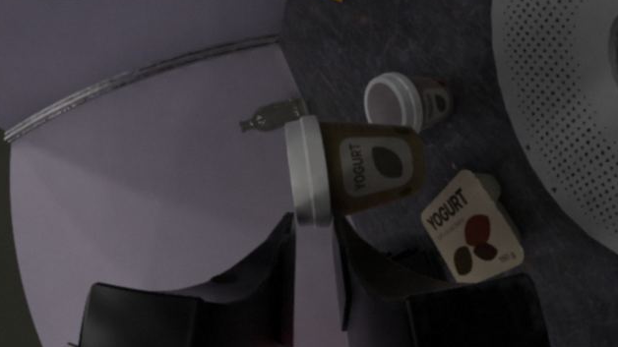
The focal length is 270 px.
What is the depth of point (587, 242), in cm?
13.7
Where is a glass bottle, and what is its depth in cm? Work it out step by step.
Pixel: (267, 115)
Endpoints: (240, 126), (307, 107)
Size in pixels = √((307 − 240)² + (126 − 107)²) = 70 px
True size ≈ 16.2 cm
Depth = focal length × true size / size in pixels = 270 × 16.2 / 70 = 62.5 cm
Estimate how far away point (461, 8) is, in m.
0.19
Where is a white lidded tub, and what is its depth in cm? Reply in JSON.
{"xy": [432, 95], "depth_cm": 22.4}
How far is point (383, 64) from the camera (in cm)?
32.7
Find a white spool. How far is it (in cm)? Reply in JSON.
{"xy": [570, 117], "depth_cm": 9.5}
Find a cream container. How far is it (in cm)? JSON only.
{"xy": [473, 212], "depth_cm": 21.0}
